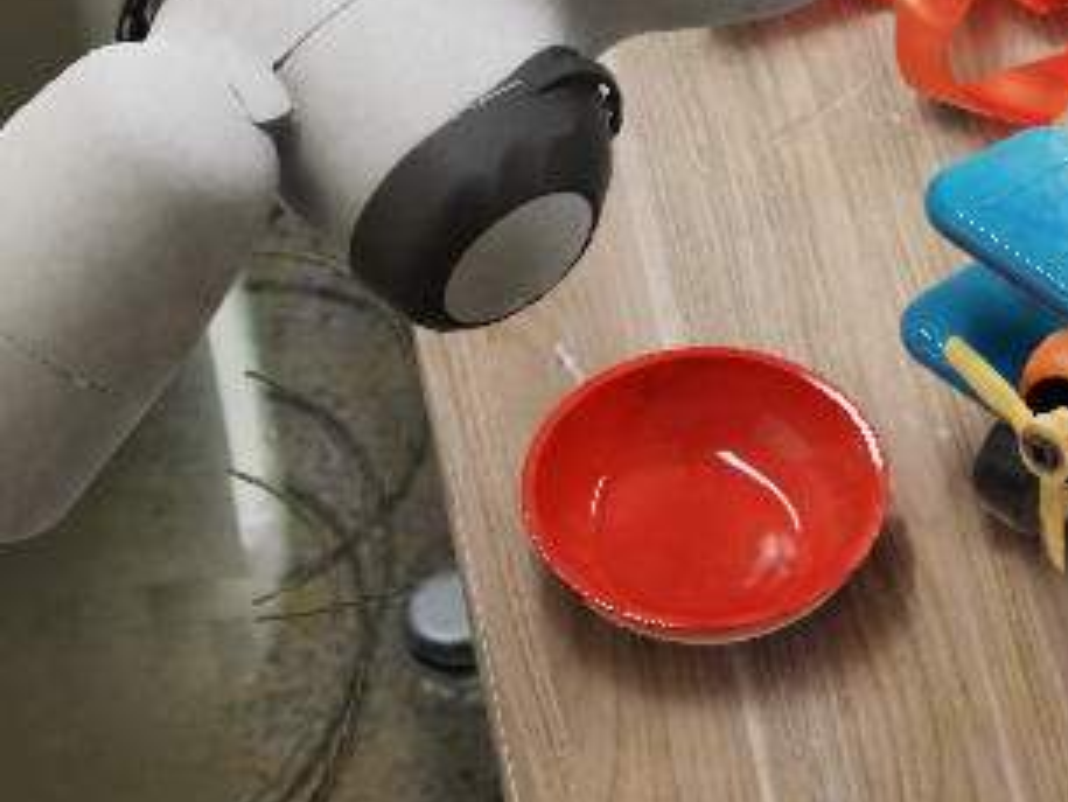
**Question:** What is the width of the red bowl at (733, 467)? Use a full sentence.
**Answer:** The red bowl at (733, 467) is roughly 0.16 meters across.

**Question:** Quick one: depth of the red bowl at (733, 467)? Use a full sentence.
**Answer:** The distance between the lens and the red bowl at (733, 467) is 3.56 meters.

